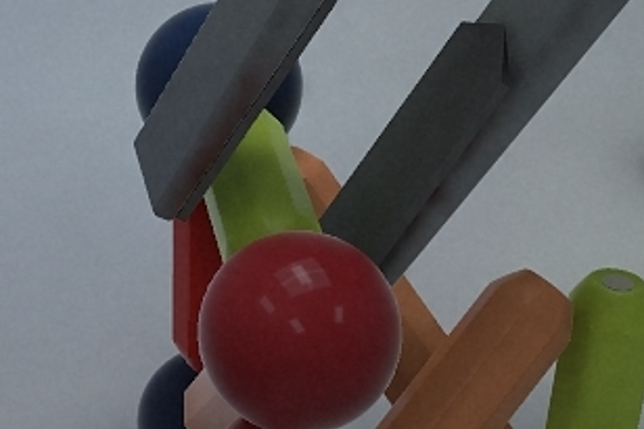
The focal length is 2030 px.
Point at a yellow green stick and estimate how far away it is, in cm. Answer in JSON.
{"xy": [613, 379], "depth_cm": 38.3}
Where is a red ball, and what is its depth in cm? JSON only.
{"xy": [291, 310], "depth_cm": 32.4}
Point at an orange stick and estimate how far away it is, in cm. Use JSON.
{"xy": [469, 367], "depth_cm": 37.5}
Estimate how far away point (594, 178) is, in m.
0.569
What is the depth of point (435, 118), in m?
0.366
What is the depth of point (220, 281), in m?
0.335
